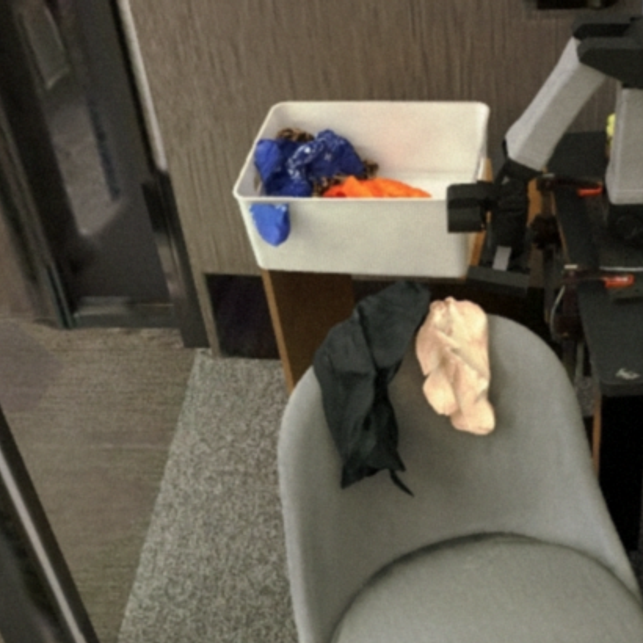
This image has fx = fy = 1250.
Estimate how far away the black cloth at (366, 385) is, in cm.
172.5
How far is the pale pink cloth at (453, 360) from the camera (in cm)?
177.5
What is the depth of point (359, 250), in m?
2.02
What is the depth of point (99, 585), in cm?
248.0
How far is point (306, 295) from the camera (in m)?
2.33
